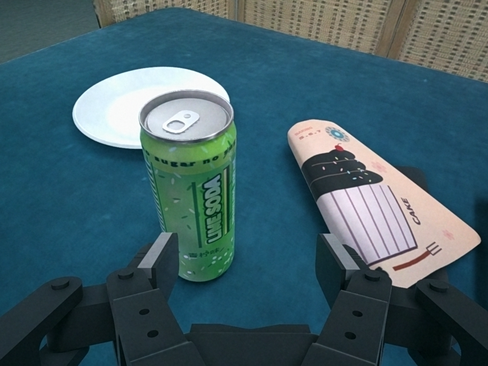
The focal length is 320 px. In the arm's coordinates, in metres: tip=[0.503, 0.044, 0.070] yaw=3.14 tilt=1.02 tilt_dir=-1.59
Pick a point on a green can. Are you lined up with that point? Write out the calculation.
Green can: at (205, 207)
Going straight down, the gripper lands at: (240, 345)
Gap right in the picture: about -0.024 m
Gap up in the picture: about 0.047 m
Picture right, in the arm's axes = (cos(yaw), sin(yaw)) = (cos(3.14), sin(3.14)) = (-1.000, 0.002)
Picture up, in the arm's axes = (-sin(yaw), cos(yaw)) = (-0.002, -1.000)
Move = gap right * picture right + gap up * picture up = -0.024 * (-1.000, 0.002) + 0.047 * (-0.002, -1.000) = (0.024, -0.047) m
Target = tip + move = (0.503, 0.044) + (0.024, -0.047) = (0.527, -0.003) m
Distance to move = sqrt(0.024^2 + (-0.047)^2) = 0.053 m
Lined up (within 0.02 m)? 0.053 >= 0.02, so no
